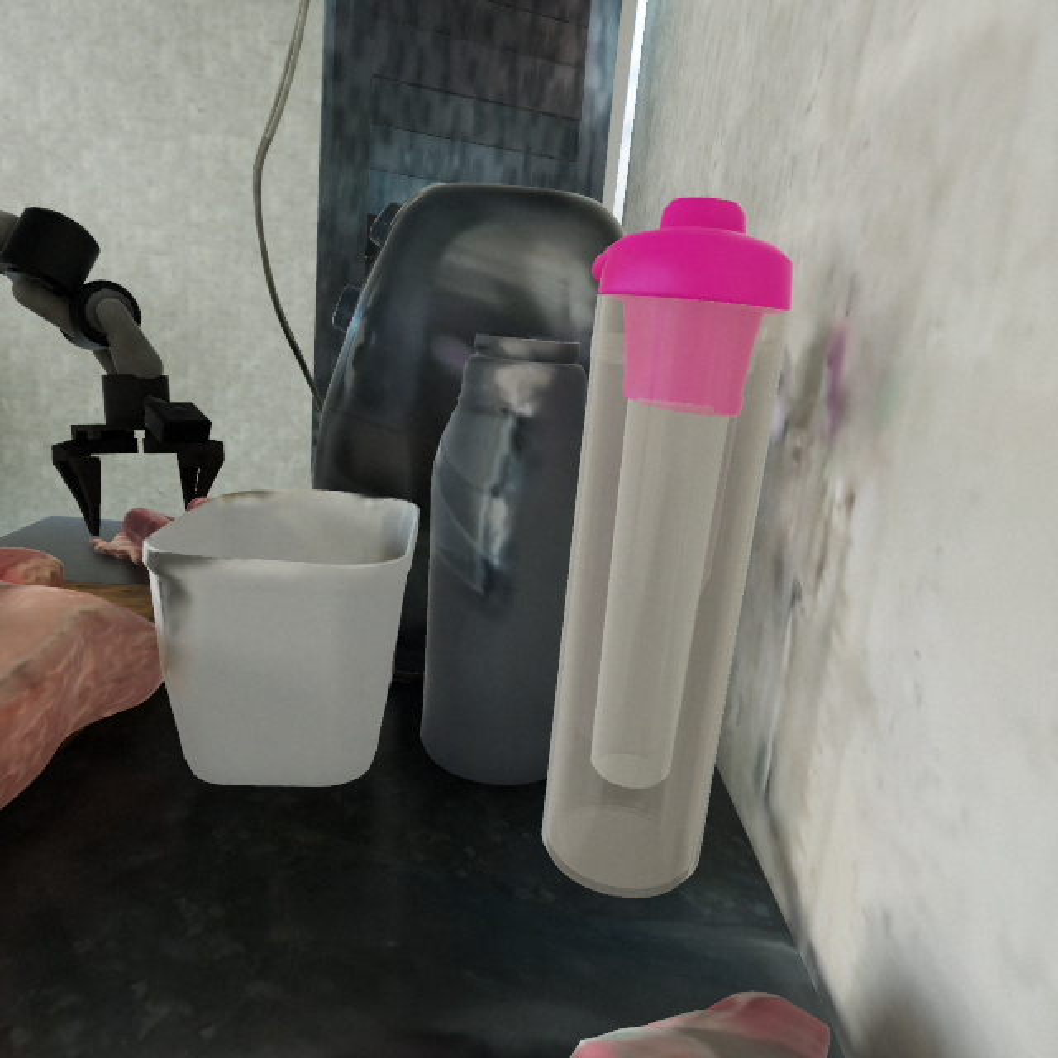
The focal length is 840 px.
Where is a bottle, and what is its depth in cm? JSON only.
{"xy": [668, 386], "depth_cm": 32.3}
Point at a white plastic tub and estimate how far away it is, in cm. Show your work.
Position in the image: (238, 667)
Endpoints: (157, 634), (396, 640)
Size in the image = √((396 - 157)² + (640 - 634)²) = 239 px
True size ≈ 11.5 cm
Depth = focal length × true size / size in the image = 840 × 11.5 / 239 = 40.4 cm
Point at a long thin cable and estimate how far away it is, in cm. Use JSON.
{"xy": [295, 40], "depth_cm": 65.3}
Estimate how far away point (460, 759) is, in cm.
46.2
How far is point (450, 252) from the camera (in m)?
0.55
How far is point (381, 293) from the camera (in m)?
0.56
